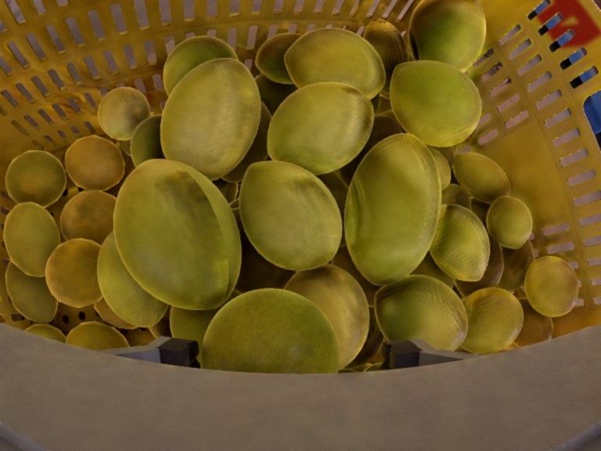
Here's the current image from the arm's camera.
Query: Could you estimate how far point 177,129 is from the camera?
1. 0.065 meters
2. 0.015 meters
3. 0.134 meters
4. 0.032 meters
Result: 3. 0.134 meters
Query: What is the distance between the camera and point 165,126?
1. 0.296 meters
2. 0.202 meters
3. 0.094 meters
4. 0.138 meters
Result: 4. 0.138 meters
Query: How far back from the lens is point 535,281?
1. 0.051 meters
2. 0.077 meters
3. 0.173 meters
4. 0.115 meters
Result: 3. 0.173 meters
Query: Let me check the distance from the lemon near 284,197 to point 429,167.
1. 0.040 meters
2. 0.244 meters
3. 0.073 meters
4. 0.133 meters
Result: 3. 0.073 meters
Query: How far off is point 470,70 from whoever took this picture?
1. 0.227 meters
2. 0.393 meters
Result: 1. 0.227 meters
Query: dist point 470,70 to point 165,126?
1. 0.114 meters
2. 0.267 meters
3. 0.174 meters
Result: 2. 0.267 meters
Query: What's the depth to point 429,167?
1. 0.136 meters
2. 0.063 meters
Result: 1. 0.136 meters
